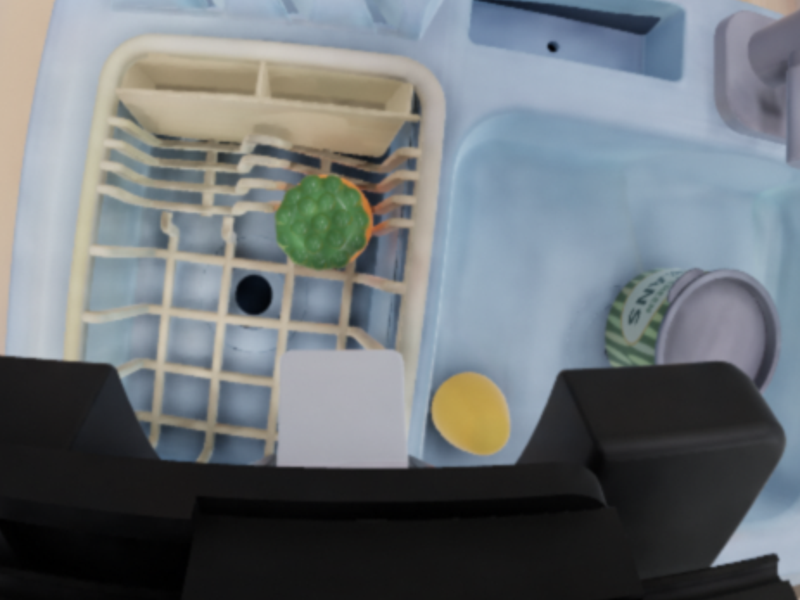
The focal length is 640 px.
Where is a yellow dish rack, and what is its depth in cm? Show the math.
Pixel: (213, 70)
Edge pixels: (74, 233), (428, 272)
Size in pixels = sqrt((428 - 74)^2 + (272 - 233)^2) = 356 px
Physical size: about 12.8 cm
Depth = focal length * physical size / size in pixels = 640 * 12.8 / 356 = 23.0 cm
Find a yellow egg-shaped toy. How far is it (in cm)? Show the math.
Pixel: (472, 395)
Edge pixels: (447, 440), (499, 389)
Size in pixels = sqrt((499 - 447)^2 + (440 - 389)^2) = 73 px
Physical size: about 3.1 cm
Depth = focal length * physical size / size in pixels = 640 * 3.1 / 73 = 27.2 cm
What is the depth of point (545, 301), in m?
0.288
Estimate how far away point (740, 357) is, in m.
0.238
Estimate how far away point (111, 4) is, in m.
0.226
